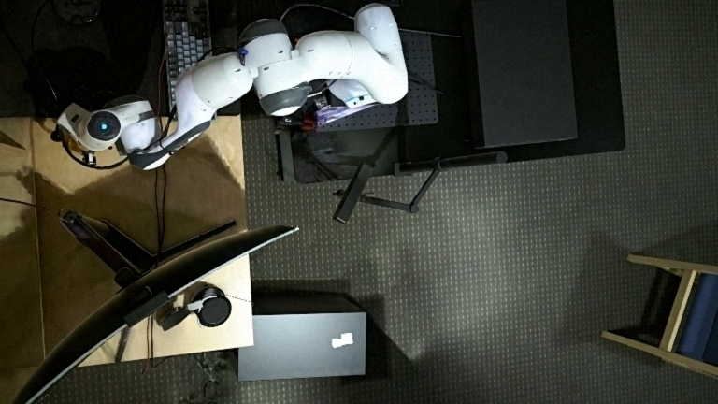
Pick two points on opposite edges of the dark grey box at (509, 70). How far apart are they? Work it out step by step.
True size ≈ 36.6 cm
Edges: (466, 75), (571, 65)
Size in the image = √((571 − 466)² + (75 − 65)²) = 105 px
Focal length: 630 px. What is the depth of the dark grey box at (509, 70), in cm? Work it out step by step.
Distance from the camera = focal length × true size / size in the image = 630 × 36.6 / 105 = 219.6 cm
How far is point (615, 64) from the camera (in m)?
2.301
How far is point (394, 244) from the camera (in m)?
2.852
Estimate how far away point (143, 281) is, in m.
1.394
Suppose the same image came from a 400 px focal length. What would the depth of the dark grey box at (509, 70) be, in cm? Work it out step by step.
Distance from the camera = focal length × true size / size in the image = 400 × 36.6 / 105 = 139.4 cm
